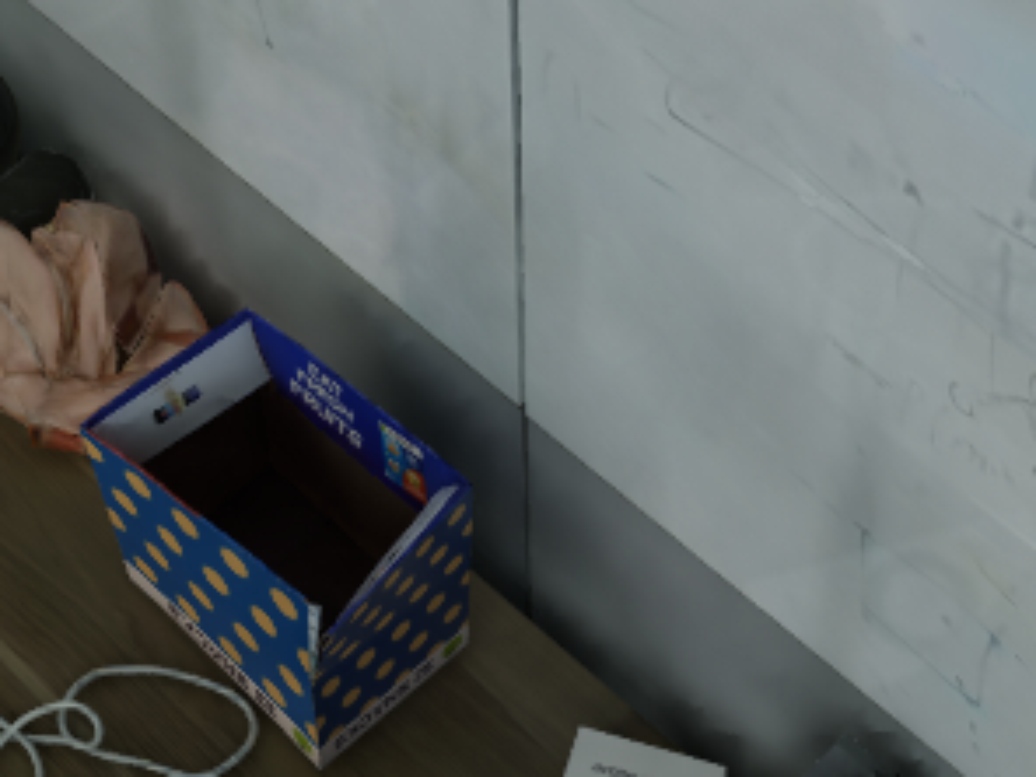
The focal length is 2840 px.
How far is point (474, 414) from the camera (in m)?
2.19
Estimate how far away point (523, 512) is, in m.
2.23
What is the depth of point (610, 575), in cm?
215.8
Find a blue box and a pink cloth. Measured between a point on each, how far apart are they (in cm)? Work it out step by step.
Blue box: at (271, 495), depth ≈ 235.2 cm
Pink cloth: at (22, 344), depth ≈ 238.6 cm
Difference across the image ≈ 24.1 cm
Depth difference = 238.6 − 235.2 = 3.4 cm
Straight-line distance = √(difference across the image² + depth difference²) = √(24.1² + 3.4²) = 24.3 cm
